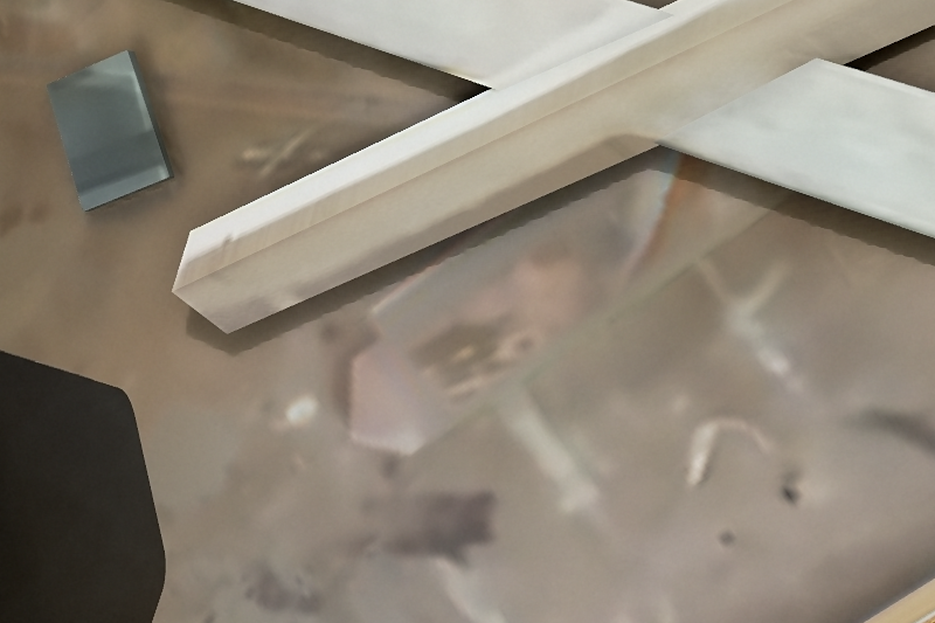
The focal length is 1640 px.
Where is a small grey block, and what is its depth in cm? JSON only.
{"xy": [115, 170], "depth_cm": 32.7}
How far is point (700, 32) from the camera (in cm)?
26.3
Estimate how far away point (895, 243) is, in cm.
26.9
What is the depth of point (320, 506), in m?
0.319
